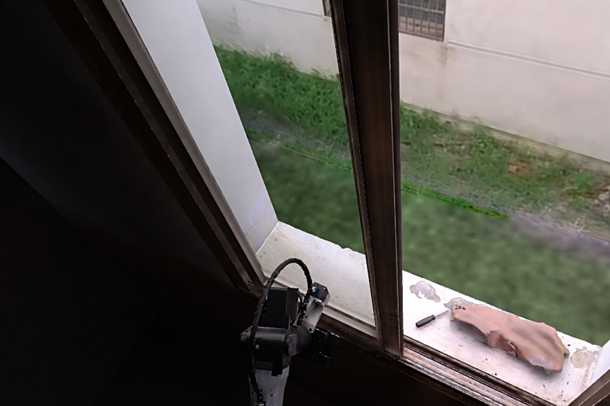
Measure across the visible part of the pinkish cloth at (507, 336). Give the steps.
True span ≈ 9.6 cm
Edge pixels: (501, 349), (518, 316)
Span in the image = √((518 − 501)² + (349 − 316)²) = 37 px
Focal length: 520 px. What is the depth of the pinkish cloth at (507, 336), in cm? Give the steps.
Depth = focal length × true span / span in the image = 520 × 9.6 / 37 = 134.9 cm
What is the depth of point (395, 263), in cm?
87.6
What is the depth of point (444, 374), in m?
1.275
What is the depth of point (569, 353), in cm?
127.8
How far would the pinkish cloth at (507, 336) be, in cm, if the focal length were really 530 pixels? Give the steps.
Depth = focal length × true span / span in the image = 530 × 9.6 / 37 = 137.5 cm
